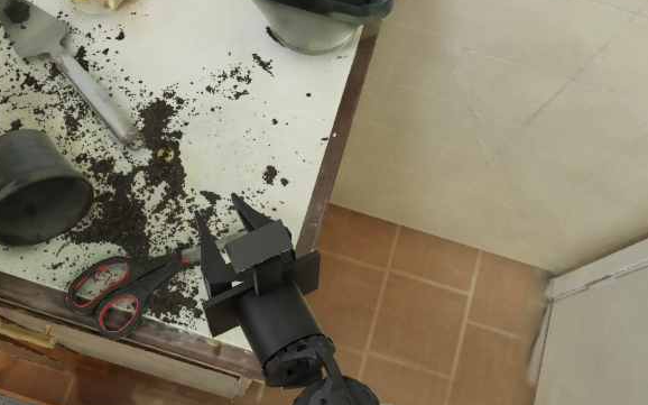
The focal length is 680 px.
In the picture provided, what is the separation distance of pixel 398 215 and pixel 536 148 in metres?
0.509

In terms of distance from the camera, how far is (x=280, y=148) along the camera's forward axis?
720 mm

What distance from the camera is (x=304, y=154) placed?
2.368 ft

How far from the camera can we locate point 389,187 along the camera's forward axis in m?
1.500

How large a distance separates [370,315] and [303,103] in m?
0.960

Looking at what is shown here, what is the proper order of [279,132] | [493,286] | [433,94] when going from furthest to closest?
[493,286] → [433,94] → [279,132]

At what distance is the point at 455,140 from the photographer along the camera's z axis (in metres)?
1.228

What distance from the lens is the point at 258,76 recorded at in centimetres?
74.3

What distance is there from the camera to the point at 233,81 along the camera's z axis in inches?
29.02

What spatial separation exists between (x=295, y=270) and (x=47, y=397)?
1148mm

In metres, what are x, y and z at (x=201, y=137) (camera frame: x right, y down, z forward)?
(-0.130, -0.068, 0.712)

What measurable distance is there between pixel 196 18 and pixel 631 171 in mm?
778

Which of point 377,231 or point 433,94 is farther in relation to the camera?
point 377,231

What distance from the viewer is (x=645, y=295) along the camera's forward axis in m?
1.293

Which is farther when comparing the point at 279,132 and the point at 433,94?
the point at 433,94

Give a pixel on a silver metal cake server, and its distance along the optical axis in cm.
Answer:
(48,29), 72.2 cm

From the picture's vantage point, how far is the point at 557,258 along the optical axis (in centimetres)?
162.1

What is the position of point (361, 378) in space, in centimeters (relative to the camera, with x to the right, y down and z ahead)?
(8.5, 40.6, 156.5)
